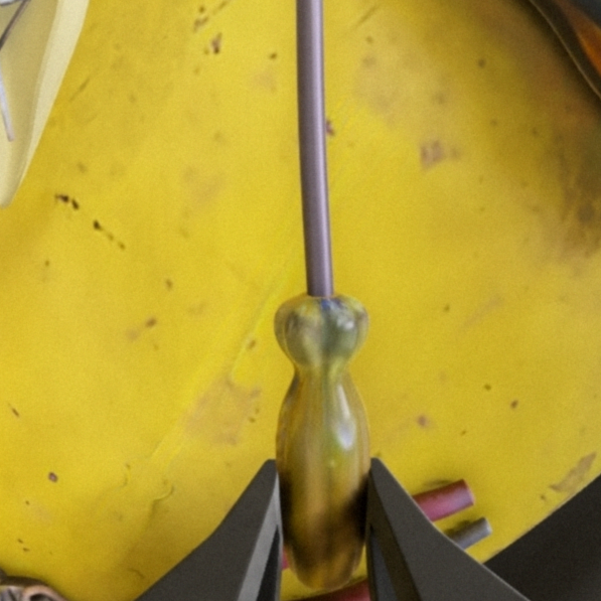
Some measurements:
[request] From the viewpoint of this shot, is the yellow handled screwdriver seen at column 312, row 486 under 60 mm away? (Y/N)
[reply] N
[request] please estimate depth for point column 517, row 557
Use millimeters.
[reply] ~437 mm
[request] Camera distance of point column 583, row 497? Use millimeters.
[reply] ~413 mm
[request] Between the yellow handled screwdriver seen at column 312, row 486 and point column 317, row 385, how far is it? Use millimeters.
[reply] ~20 mm
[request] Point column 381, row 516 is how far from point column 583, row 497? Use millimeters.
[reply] ~476 mm
